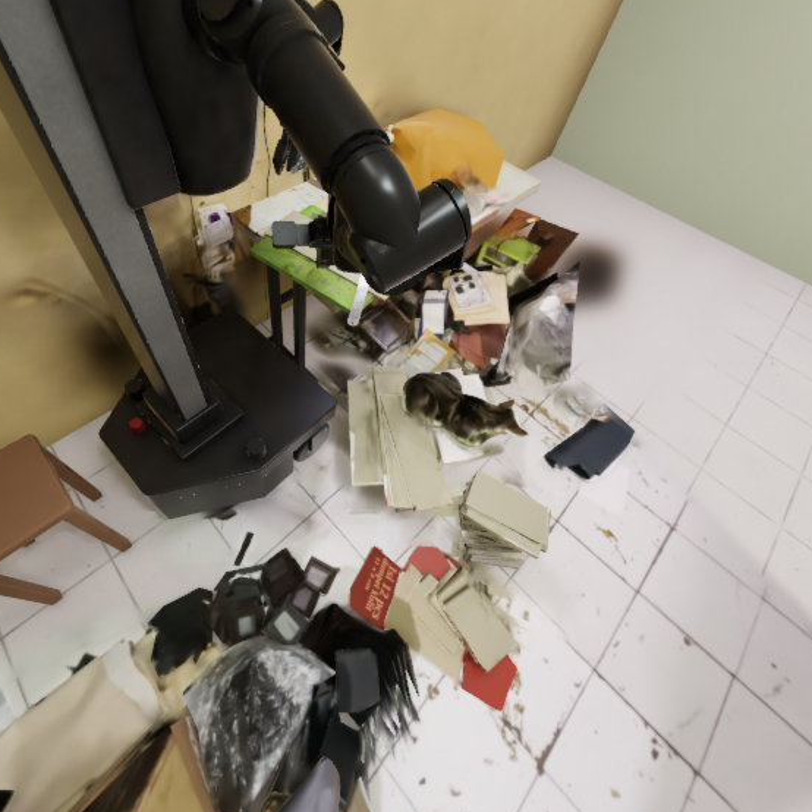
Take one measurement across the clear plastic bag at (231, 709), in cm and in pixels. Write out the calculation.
Real span ≈ 29.0 cm
Edges: (190, 683), (289, 745)
Apparent span = sqrt((289 - 190)^2 + (745 - 683)^2) = 117 px
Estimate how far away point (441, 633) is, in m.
1.226
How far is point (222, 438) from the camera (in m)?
1.229
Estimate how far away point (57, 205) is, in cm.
66.9
